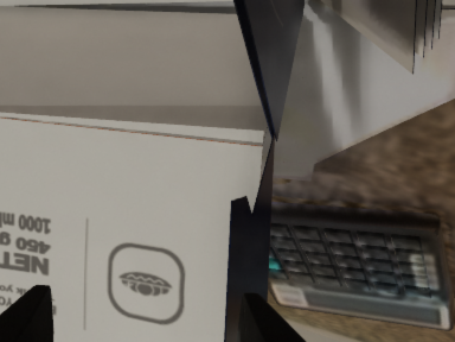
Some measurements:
How far must the end effector move forward until its tips are level with the calculator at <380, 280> in cm?
=> About 22 centimetres along the axis.
Is the calculator located on the left relative to the gripper in this image? (yes/no)
=> No.
Is the spot at <135, 121> less than 21 centimetres away from the gripper tips or not? (yes/no)
=> Yes.
